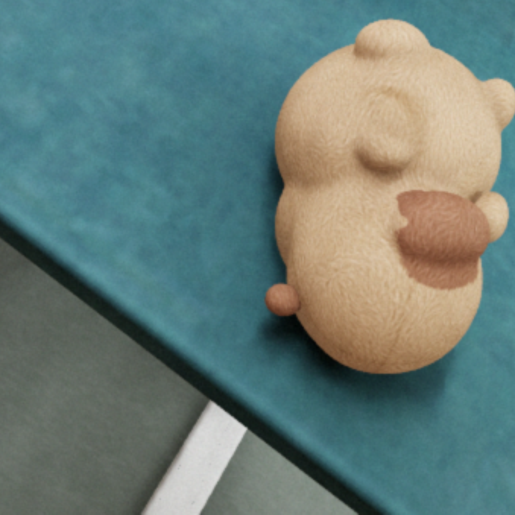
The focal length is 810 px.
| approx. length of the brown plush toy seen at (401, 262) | 20.4 cm |
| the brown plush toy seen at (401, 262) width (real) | 13.1 cm |
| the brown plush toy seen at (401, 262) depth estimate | 42.8 cm |
